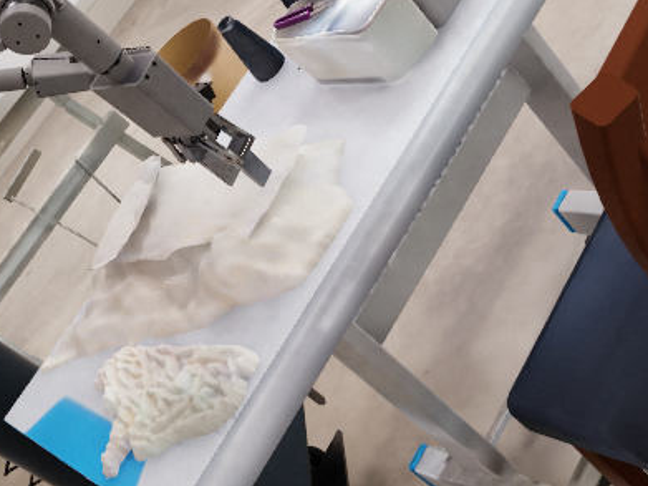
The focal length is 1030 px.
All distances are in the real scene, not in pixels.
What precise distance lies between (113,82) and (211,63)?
1911 mm

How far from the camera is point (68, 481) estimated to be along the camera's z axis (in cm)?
174.4

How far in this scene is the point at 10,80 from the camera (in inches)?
70.60

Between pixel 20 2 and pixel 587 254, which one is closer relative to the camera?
pixel 20 2

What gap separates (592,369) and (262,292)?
15.71 inches

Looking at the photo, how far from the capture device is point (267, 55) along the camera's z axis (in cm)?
156.1

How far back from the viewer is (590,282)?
127.3 cm

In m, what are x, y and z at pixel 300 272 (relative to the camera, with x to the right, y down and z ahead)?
(-0.027, 0.034, 1.187)

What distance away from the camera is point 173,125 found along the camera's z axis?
1119 mm

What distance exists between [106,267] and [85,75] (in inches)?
18.41

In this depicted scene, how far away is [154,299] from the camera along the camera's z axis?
1355 millimetres

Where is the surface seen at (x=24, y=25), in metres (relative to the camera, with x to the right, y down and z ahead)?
(-0.276, -0.200, 0.956)

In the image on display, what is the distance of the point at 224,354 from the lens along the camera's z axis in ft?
3.868

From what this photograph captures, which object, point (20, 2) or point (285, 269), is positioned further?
point (285, 269)

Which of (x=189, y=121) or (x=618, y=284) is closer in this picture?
(x=189, y=121)

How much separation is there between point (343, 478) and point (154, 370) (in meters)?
0.784

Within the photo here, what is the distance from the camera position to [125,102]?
3.656ft
